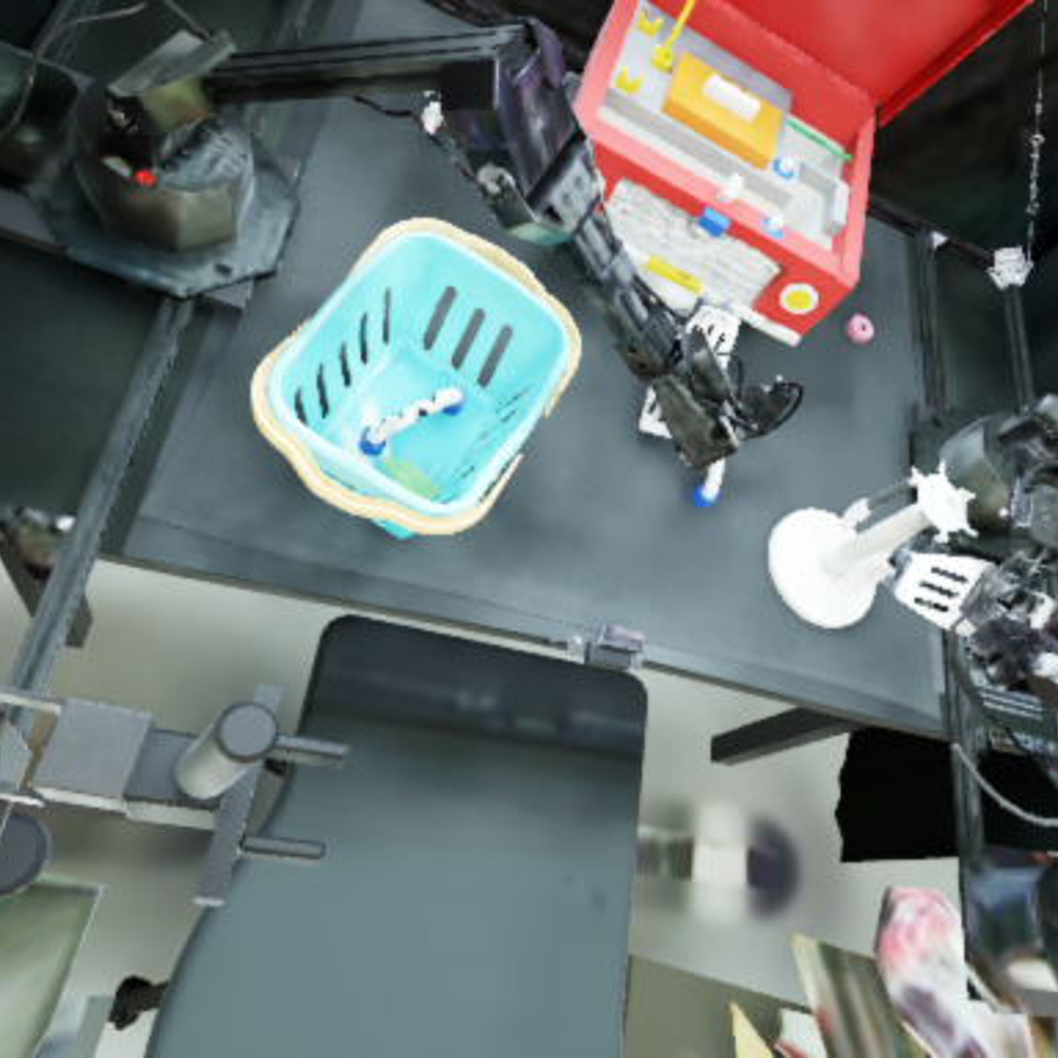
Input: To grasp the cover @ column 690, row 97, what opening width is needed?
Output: 6 centimetres.
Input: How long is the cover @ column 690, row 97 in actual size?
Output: 12 centimetres.
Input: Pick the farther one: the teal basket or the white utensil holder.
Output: The white utensil holder.
